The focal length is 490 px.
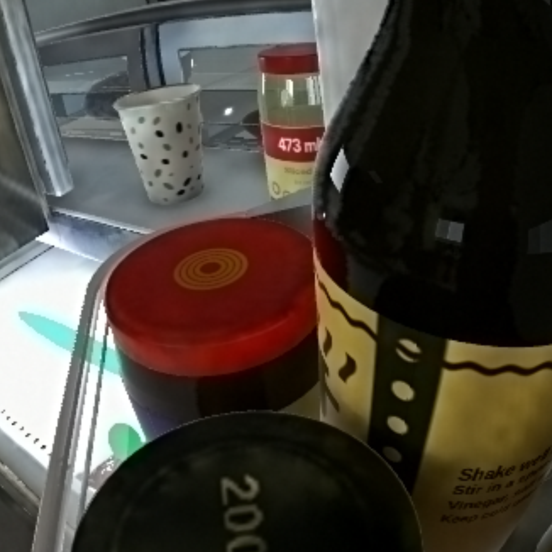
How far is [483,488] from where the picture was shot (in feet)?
0.28

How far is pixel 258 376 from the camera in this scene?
119 millimetres

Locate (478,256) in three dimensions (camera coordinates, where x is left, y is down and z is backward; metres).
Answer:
(-0.026, -0.003, -0.061)

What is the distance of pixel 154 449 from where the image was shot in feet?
0.28

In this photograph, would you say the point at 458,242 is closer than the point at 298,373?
Yes

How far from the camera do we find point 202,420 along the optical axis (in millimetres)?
91

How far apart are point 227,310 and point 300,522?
0.06 m

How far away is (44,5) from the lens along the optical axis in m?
0.82

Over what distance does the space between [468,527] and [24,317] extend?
13.3 cm

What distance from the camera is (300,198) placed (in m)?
0.18

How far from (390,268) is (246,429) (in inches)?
1.63

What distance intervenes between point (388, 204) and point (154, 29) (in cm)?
60.4

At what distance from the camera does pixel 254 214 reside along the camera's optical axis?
0.553 feet

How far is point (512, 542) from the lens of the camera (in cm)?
14.5

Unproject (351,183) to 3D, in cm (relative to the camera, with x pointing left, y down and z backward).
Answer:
(-1.1, -1.4, -7.2)

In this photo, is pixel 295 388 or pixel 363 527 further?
pixel 295 388

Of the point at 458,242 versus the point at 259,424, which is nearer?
the point at 458,242
